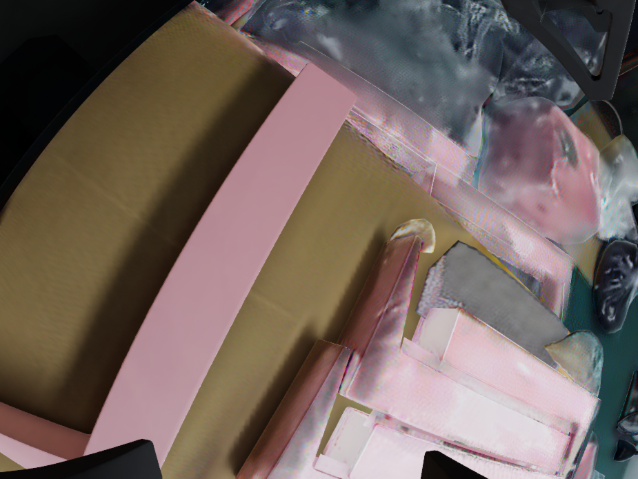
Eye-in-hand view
[request] Now determine: the spot at 194,169 or the spot at 403,58, which is farther from the camera?
[reply] spot at 403,58
[request] How far back from the lens is the spot at 345,241, in millimeters? Number only.
[reply] 245
[request] Estimate the camera's range to the spot at 105,418. (in millimeters) Number only.
[reply] 139
